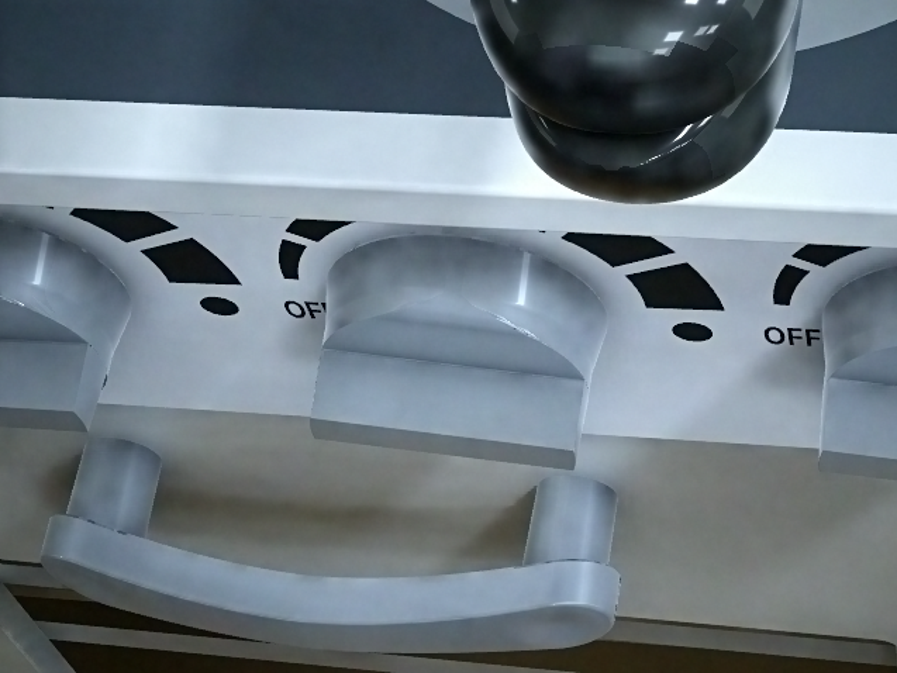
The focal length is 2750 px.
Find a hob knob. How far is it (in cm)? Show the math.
Position in the image: (403, 328)
Edges: (325, 328), (595, 362)
Span in the image = √((595 - 325)² + (362 - 328)²) = 272 px
True span ≈ 3.8 cm
Distance from the camera = focal length · true span / span in the image = 2750 · 3.8 / 272 = 38.4 cm
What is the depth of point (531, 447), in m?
0.381
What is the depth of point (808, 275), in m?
0.374
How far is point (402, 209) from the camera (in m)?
0.342
